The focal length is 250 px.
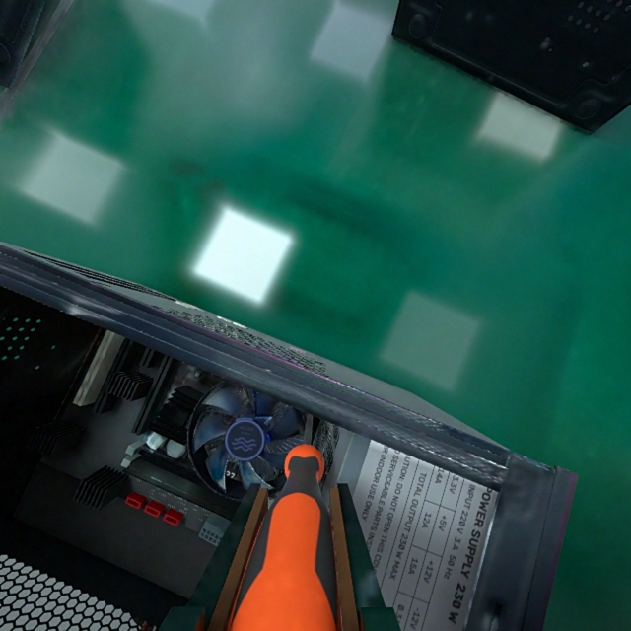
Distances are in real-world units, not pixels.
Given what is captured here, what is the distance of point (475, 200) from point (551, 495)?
0.298m

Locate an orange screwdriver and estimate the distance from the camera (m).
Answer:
[303, 553], 0.057 m

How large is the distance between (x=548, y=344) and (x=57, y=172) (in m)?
0.612

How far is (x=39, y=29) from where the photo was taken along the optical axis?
1.067ft

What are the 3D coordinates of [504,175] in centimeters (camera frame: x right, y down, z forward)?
(22.5, -16.7, 29.6)

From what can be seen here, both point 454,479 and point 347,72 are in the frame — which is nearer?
point 454,479

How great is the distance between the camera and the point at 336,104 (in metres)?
0.308

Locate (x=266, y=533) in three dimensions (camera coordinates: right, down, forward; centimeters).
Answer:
(-1.3, 5.7, 6.5)

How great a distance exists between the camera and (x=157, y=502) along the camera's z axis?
0.243 metres

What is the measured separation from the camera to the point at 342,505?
0.080m

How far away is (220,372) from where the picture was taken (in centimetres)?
10.9

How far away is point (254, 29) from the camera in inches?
12.60

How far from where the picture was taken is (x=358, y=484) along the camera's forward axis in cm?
11.4

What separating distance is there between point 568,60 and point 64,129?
0.576m

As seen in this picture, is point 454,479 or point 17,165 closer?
point 454,479

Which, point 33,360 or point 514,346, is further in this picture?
point 514,346

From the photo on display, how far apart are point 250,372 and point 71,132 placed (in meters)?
0.425

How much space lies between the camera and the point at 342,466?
0.115 m
